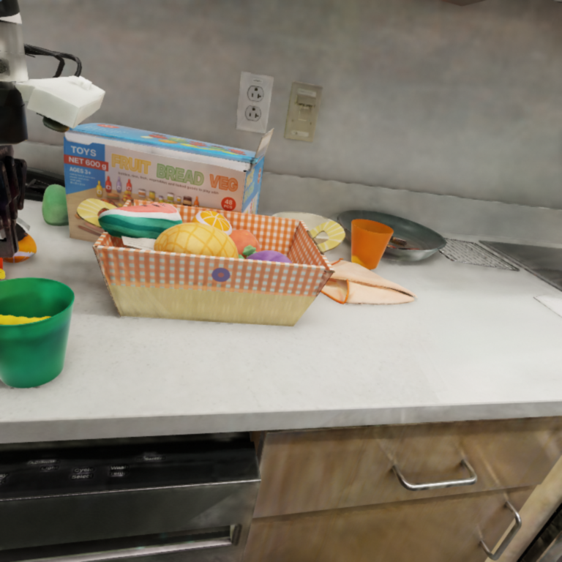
[request] How far off is the peach cloth at pixel <350, 281> from whoever took this picture? Roughly is fine. Answer in a sentence.
[reply] The estimated depth of the peach cloth at pixel <350, 281> from the camera is 64 cm.
[request] Can you see whether the spot at <260, 418> or the flat white sheet at pixel <557, 308> is farther from the camera? Answer in a sentence.
[reply] Of the spot at <260, 418> and the flat white sheet at pixel <557, 308>, the one sitting further away is the flat white sheet at pixel <557, 308>.
[request] Not the pixel distance, the real one: how far is the cup at pixel <375, 241> from the checked container at pixel <277, 297>? Roughly is fine. Answer in a sentence.
[reply] The vector from the cup at pixel <375, 241> to the checked container at pixel <277, 297> has a length of 30 cm.
[request] What's the camera depth reading for the spot at <216, 375>? Roughly is fine. Answer in a sentence.
[reply] The spot at <216, 375> is at a depth of 41 cm.
[request] Checking: how far is the checked container at pixel <277, 297> from my camera right now? Roughly is fine. Answer in a sentence.
[reply] From where the picture was taken, the checked container at pixel <277, 297> is about 47 cm away.
[request] Estimate the camera's range to the cup at pixel <375, 241>. Roughly is fine. Answer in a sentence.
[reply] The cup at pixel <375, 241> is at a depth of 70 cm.
[request] depth of the toy watermelon slice at pixel <124, 223>
Roughly is fine. Answer in a sentence.
[reply] From the viewpoint of this photo, the toy watermelon slice at pixel <124, 223> is 44 cm away.
